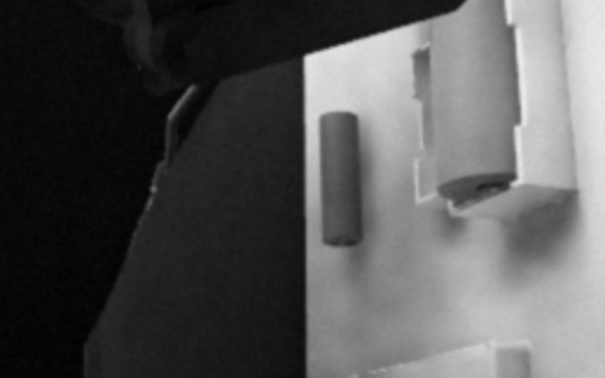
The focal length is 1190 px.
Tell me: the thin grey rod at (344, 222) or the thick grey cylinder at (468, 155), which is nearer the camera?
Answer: thick grey cylinder
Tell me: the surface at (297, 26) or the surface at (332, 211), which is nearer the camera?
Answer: surface at (297, 26)
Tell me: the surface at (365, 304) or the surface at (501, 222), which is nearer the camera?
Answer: surface at (501, 222)
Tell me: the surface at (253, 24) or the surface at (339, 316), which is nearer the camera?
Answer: surface at (253, 24)
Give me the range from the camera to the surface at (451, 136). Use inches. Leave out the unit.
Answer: 13.2
